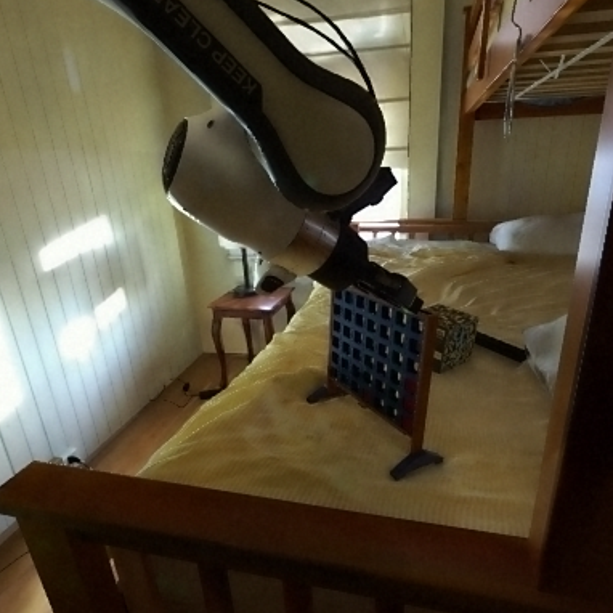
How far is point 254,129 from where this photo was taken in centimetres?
31.4

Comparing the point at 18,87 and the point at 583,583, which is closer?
the point at 583,583

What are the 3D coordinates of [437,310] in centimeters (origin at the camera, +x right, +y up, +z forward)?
(32.0, -1.2, 102.3)

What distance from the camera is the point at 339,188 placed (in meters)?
0.338

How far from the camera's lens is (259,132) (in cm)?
31.4

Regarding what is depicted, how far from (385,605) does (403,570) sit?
8.4 centimetres

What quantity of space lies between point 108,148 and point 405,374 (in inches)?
78.90

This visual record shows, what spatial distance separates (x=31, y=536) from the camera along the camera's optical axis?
53.0cm

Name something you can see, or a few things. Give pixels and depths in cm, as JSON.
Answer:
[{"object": "bedside table", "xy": [276, 300], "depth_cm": 237.2}, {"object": "blue gameboard", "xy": [353, 304], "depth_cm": 75.4}]

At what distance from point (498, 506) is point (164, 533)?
40.7 centimetres

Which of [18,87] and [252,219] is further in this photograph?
[18,87]

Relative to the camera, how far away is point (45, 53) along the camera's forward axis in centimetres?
178.9

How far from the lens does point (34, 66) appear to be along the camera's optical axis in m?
1.740

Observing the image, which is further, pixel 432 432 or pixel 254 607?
pixel 432 432

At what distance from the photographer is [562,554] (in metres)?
0.323

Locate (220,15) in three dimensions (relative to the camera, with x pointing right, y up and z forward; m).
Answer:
(-0.051, 0.179, 0.280)

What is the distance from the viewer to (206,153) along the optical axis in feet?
1.274

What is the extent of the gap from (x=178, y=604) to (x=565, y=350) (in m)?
0.617
